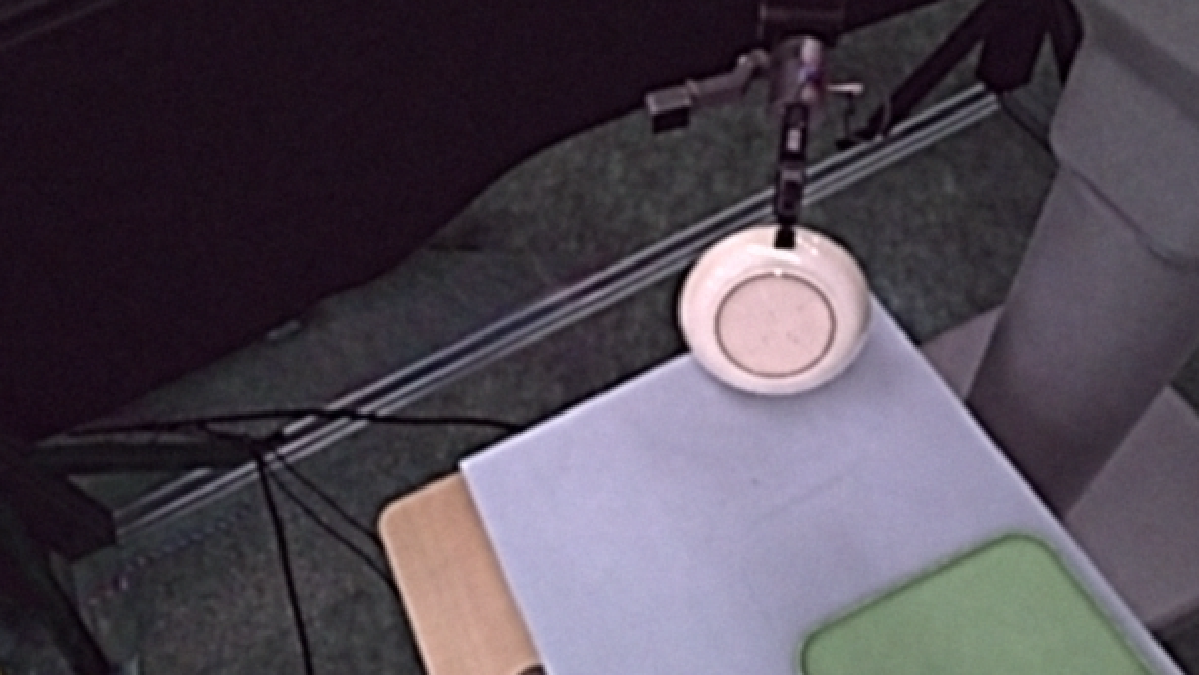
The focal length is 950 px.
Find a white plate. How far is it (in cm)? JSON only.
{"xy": [726, 311], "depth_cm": 89.9}
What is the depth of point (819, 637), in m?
0.853
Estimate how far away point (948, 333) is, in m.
1.439
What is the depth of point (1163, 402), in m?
1.323
